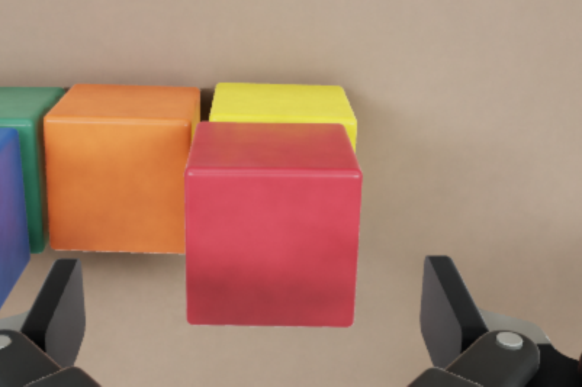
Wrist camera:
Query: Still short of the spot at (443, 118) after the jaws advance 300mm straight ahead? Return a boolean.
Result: False
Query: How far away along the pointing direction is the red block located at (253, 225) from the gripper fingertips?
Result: That'd be 14mm.
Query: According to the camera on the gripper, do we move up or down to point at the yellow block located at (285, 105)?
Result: Nudge it up.
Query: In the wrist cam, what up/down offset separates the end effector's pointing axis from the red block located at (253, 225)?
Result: Offset is 6mm up.
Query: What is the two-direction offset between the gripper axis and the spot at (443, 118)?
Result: You'd go 76mm right and 8mm up.
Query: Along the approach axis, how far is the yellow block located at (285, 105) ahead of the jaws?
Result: The yellow block located at (285, 105): 80mm.
